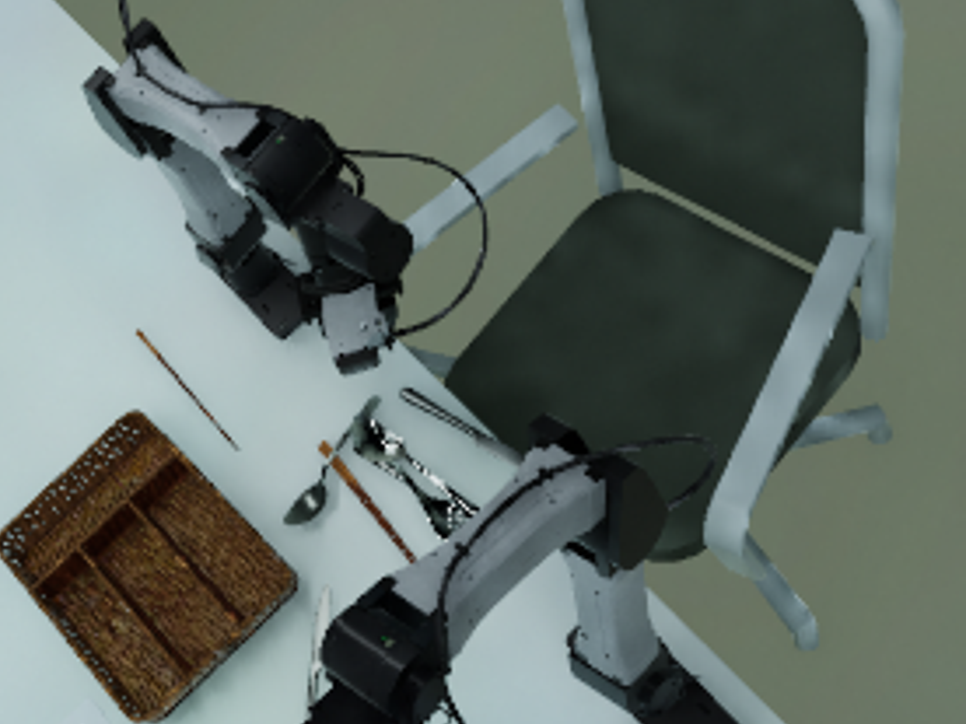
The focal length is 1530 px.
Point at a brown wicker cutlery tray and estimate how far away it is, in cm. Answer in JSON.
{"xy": [141, 610], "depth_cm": 177.7}
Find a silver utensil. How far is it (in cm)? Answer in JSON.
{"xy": [372, 449], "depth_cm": 175.6}
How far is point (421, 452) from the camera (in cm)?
174.6
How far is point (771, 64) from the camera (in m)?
1.709
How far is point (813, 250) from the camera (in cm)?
192.7
